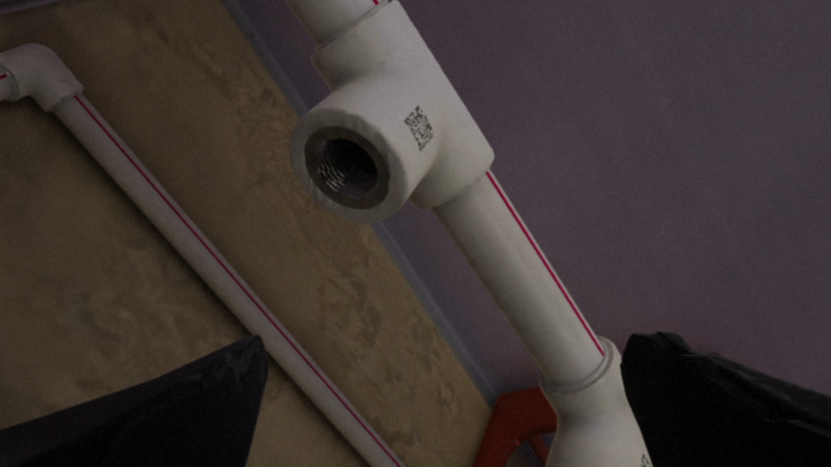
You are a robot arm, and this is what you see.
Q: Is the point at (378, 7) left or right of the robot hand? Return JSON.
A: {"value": "left"}
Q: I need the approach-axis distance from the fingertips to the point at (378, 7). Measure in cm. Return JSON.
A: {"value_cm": 9.8}
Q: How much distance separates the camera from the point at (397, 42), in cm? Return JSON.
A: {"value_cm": 19.2}
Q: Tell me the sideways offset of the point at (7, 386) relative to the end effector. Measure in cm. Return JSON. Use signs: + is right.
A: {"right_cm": -29.7}
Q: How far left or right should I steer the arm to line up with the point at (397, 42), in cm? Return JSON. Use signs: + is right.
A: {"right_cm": -1.8}
